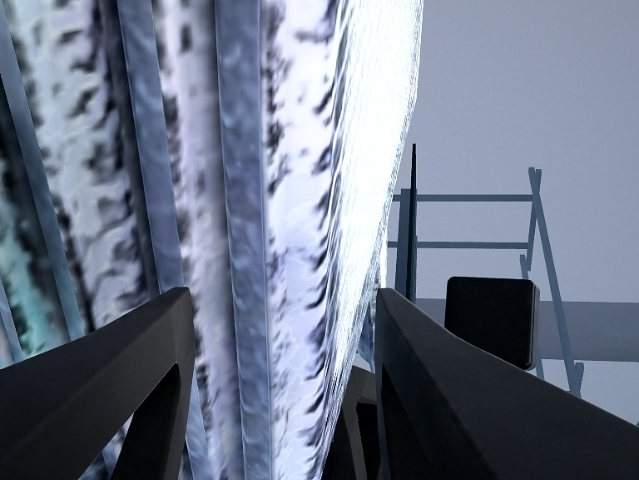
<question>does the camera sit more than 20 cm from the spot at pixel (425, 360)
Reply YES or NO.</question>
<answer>NO</answer>
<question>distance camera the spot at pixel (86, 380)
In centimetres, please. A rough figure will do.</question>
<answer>8 cm, roughly.</answer>
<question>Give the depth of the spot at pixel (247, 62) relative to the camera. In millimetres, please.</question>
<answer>It's roughly 113 mm from the lens.</answer>
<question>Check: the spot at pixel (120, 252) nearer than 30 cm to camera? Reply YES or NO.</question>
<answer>YES</answer>
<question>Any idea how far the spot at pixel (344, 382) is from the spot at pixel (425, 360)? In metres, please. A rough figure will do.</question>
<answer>Around 0.12 m.</answer>
